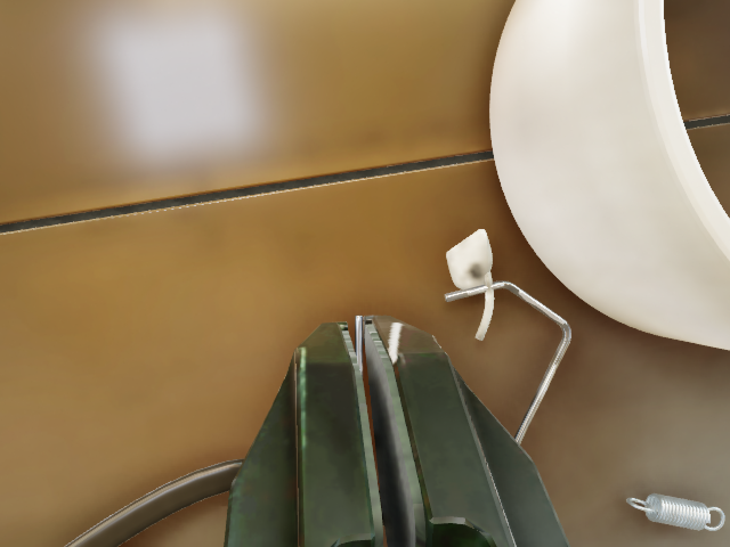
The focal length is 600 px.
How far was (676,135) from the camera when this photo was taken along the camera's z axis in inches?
2.47

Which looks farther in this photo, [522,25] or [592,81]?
[522,25]

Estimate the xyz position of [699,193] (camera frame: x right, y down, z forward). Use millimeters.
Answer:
(35, -8, 63)

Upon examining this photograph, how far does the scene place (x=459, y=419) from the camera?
68 mm

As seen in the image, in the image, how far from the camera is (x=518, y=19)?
0.328ft

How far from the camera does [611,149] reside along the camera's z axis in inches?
2.84

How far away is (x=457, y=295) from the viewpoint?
110 millimetres

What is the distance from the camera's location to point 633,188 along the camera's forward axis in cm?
7.1

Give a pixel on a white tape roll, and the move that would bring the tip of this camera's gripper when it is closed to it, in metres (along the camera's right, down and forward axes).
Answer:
[580,76], offset (0.028, -0.036, -0.035)

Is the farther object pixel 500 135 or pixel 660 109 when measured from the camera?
pixel 500 135

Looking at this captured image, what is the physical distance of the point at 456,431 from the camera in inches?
2.60

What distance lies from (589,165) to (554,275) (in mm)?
38

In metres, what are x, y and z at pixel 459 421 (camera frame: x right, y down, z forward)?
(0.010, 0.016, 0.067)

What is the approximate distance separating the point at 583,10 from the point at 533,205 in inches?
1.35

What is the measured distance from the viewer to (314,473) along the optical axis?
0.062 meters

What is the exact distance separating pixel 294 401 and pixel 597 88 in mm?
54
